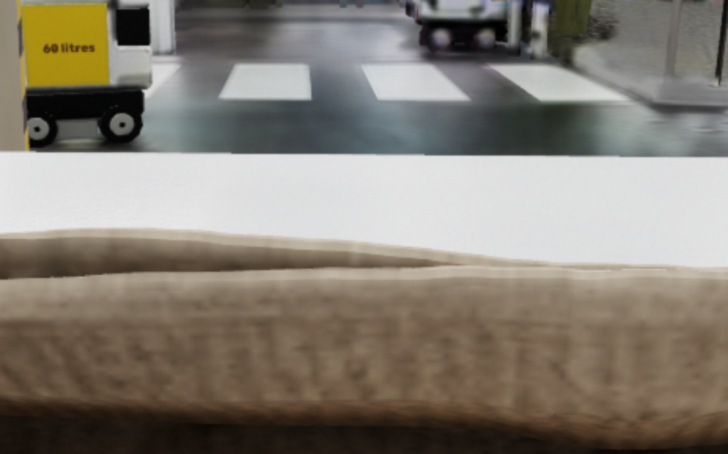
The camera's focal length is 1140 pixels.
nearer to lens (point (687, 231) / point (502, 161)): Point (687, 231)
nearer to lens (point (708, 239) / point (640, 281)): Point (640, 281)
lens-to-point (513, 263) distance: 201 mm
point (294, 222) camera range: 471 mm
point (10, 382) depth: 209 mm
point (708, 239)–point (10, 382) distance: 322 mm
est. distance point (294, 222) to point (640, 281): 286 mm
